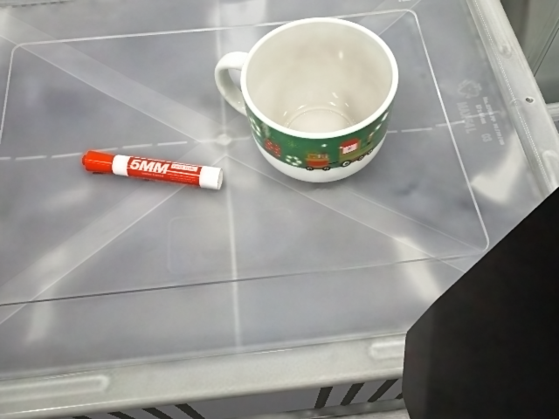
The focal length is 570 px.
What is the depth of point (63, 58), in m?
0.563
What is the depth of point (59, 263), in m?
0.453
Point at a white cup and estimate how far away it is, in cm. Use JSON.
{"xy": [301, 106], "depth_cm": 51.8}
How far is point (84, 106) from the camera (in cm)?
53.8
